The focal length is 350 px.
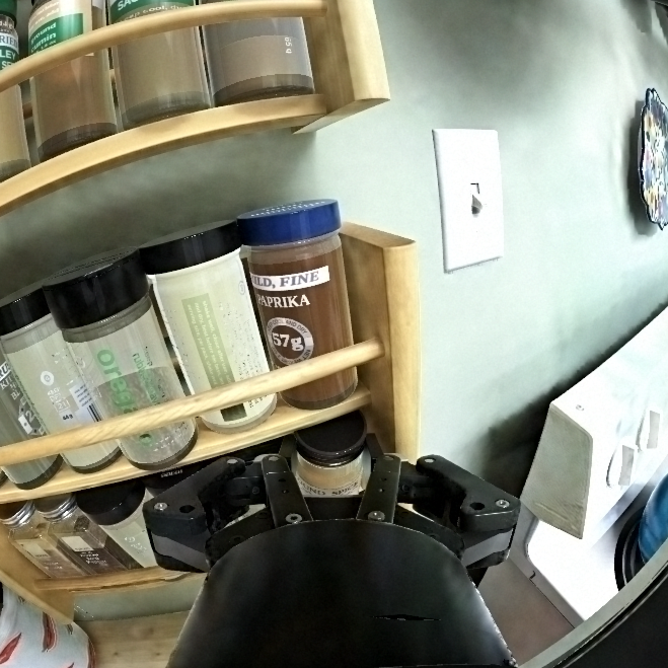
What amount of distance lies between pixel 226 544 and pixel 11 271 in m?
0.207

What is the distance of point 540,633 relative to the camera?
31.4 cm

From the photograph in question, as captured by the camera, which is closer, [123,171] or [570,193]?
[123,171]

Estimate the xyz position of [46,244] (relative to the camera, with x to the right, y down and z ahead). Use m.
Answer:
(-0.174, -0.053, 0.153)

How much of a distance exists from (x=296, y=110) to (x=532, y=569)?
536mm

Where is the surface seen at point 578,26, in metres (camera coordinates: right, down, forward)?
(0.293, -0.356, 0.217)

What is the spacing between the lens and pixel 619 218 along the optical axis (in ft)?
1.166

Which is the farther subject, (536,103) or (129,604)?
(129,604)

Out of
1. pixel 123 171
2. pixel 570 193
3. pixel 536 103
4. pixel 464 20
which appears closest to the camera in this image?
pixel 123 171

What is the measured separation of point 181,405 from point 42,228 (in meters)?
0.145

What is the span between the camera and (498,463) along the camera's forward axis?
44.4cm

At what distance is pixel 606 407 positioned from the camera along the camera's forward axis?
0.253 metres

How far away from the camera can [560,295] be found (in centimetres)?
34.9

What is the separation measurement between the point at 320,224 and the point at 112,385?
0.116 m

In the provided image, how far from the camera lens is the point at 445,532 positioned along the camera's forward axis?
9.6cm

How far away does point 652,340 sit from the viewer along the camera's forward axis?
1.042 feet

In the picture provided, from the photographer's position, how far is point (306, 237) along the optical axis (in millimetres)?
144

